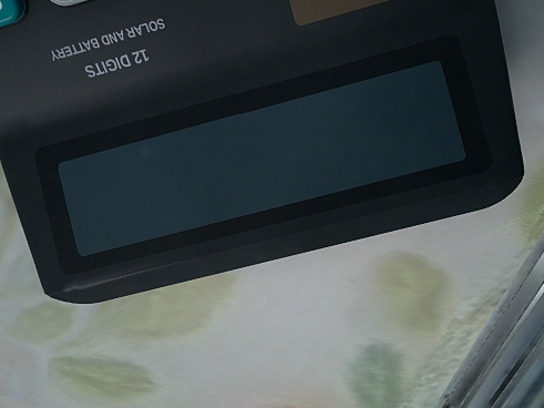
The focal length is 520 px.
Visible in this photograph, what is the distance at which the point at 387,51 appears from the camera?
4.34 inches

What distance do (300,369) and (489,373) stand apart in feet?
0.28

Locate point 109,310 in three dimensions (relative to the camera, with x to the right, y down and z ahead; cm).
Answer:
(-5.5, 3.6, 18.7)

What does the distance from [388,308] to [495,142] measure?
92 mm

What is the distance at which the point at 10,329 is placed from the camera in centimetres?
19.2

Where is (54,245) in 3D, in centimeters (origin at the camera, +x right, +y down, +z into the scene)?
(-5.0, 0.9, 12.5)

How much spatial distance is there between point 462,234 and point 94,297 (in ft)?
0.36

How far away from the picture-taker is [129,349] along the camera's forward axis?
19.7 cm

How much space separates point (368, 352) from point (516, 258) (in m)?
0.06

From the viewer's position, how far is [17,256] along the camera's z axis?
17.4cm

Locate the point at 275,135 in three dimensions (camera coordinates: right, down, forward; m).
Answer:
(0.001, -0.015, 0.115)

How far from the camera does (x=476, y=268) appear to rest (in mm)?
175

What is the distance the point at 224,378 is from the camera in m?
0.20

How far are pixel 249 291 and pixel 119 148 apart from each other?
0.257ft

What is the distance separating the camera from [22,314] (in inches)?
7.39

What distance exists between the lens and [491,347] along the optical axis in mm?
226

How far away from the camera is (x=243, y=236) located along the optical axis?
0.388 ft

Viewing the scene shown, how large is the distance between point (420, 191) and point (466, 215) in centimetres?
6.0
